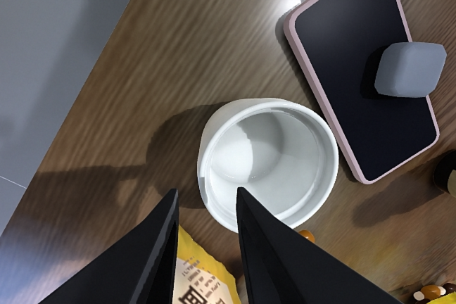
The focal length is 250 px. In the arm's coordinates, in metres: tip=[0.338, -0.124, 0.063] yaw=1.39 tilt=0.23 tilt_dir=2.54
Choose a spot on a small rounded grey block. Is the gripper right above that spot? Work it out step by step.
Small rounded grey block: at (395, 70)
Going straight down, the gripper lands at: (202, 178)
Error right in the picture ≈ 0.133 m
Error up in the picture ≈ 0.054 m
Picture right, in the arm's axes = (cos(yaw), sin(yaw)) = (cos(1.39), sin(1.39)) = (0.180, 0.984)
Picture up, in the arm's axes = (-sin(yaw), cos(yaw)) = (-0.984, 0.180)
Move = error right · picture right + error up · picture up = 0.133 · (0.180, 0.984) + 0.054 · (-0.984, 0.180) = (-0.029, 0.141) m
New position = tip + move = (0.338, -0.124) + (-0.029, 0.141) = (0.309, 0.017) m
Distance to move = √((-0.029)² + 0.141²) = 0.144 m
Lined up (within 0.02 m)? 0.144 ≥ 0.02, so no
